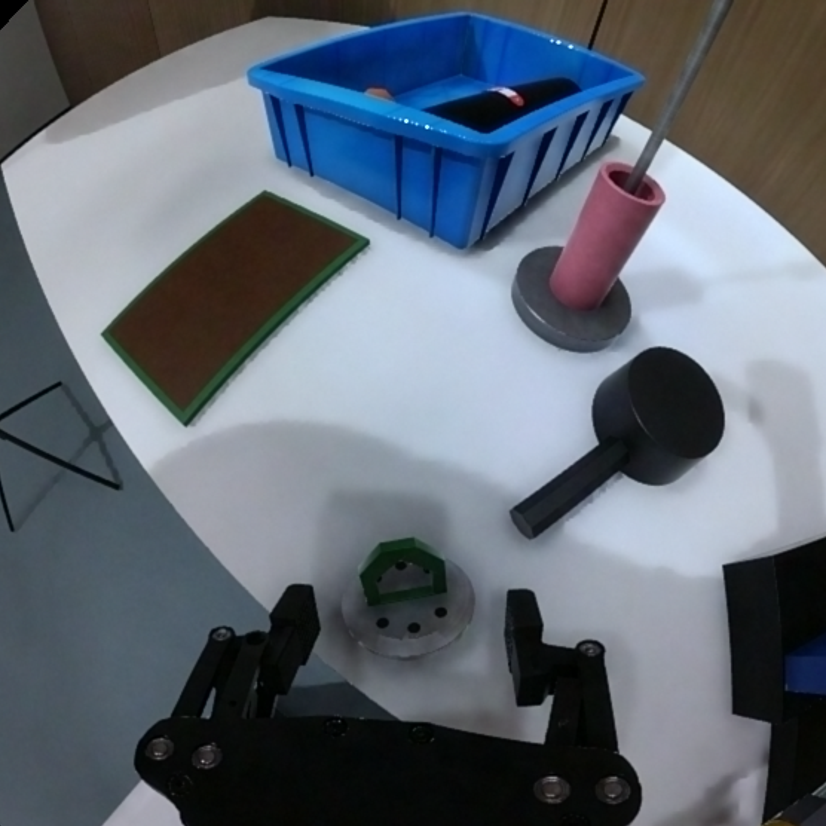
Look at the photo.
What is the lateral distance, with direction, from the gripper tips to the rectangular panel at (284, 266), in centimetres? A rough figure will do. 7 centimetres left
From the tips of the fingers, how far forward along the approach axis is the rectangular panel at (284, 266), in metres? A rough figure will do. 0.10 metres
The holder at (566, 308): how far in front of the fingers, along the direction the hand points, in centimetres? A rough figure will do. 9 centimetres
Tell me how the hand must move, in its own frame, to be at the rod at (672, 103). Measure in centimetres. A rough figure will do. 9 centimetres right, 16 centimetres up and 1 centimetre forward
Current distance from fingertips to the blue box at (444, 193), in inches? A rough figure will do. 7 inches
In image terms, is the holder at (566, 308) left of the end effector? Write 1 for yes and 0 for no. 0
